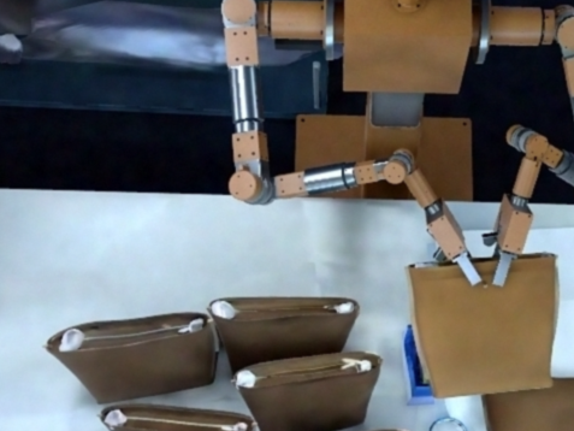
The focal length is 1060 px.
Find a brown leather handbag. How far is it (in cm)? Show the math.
Position in the image: (478, 332)
Edge pixels: (412, 331), (558, 316)
Apparent span = sqrt((558 - 412)^2 + (331 - 316)^2) = 147 px
Actual span ≈ 32.0 cm
Distance from the camera = focal length * actual span / apparent span = 1060 * 32.0 / 147 = 230.7 cm
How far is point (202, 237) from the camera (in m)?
2.708
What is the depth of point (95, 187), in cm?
357.0
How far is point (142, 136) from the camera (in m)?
3.630
